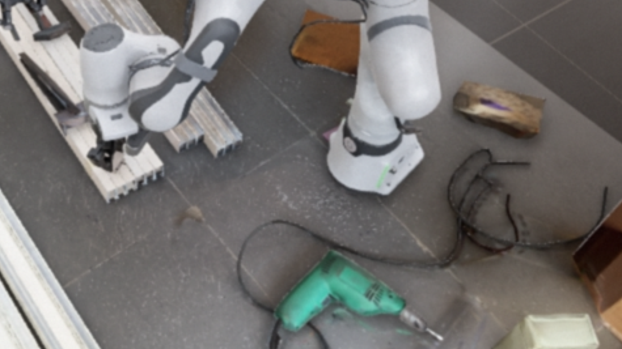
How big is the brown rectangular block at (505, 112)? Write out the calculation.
Actual size ~ 20.8 cm
Opposite edges: (453, 100), (540, 120)
Apparent size = sqrt((540 - 453)**2 + (120 - 100)**2) = 89 px
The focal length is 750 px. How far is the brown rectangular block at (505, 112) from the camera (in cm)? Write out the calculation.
Depth = focal length * actual size / apparent size = 750 * 20.8 / 89 = 175.3 cm
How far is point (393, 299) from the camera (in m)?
1.402
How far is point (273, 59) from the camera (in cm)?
185.0
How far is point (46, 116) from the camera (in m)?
1.650
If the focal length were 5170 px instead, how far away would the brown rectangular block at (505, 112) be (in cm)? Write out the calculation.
Depth = focal length * actual size / apparent size = 5170 * 20.8 / 89 = 1208.3 cm
